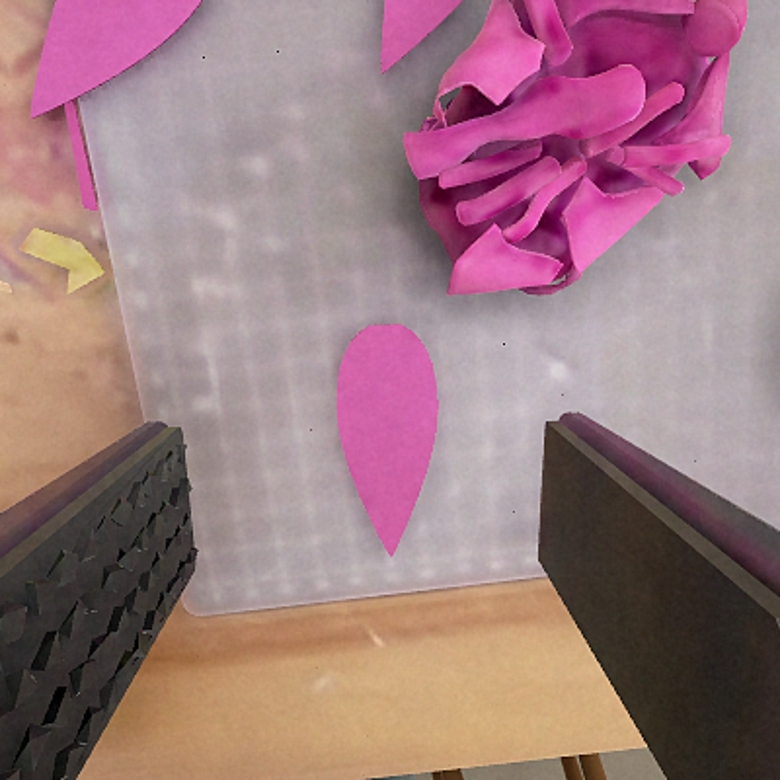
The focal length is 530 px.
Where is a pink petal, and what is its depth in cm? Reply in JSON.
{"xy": [392, 412], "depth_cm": 13.8}
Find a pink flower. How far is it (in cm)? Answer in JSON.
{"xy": [566, 158], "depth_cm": 10.2}
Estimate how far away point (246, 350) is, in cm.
13.7
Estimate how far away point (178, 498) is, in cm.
7.8
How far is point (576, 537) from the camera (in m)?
0.07
